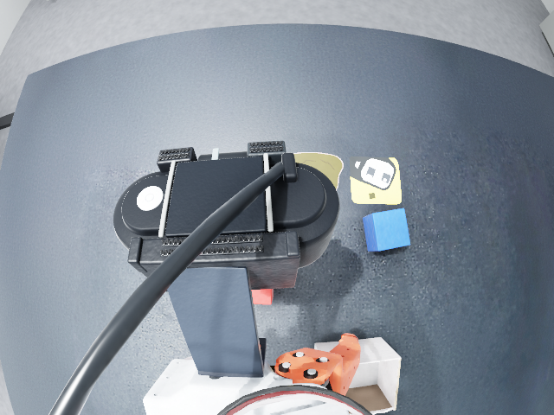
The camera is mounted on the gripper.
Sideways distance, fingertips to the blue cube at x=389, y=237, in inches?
right 3.6 inches

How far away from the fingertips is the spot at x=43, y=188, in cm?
30.1 centimeters

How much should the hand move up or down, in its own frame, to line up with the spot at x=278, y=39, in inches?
up 10.6 inches

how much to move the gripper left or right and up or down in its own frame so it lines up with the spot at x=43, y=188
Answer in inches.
left 10.6 inches, up 4.3 inches

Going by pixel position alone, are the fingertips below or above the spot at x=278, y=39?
below

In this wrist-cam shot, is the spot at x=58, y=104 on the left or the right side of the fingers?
left

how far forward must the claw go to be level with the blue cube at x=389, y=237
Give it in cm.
3.3 centimeters

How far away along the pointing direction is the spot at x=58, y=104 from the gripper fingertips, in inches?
3.6 inches

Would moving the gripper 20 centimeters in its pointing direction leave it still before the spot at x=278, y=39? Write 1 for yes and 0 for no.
0

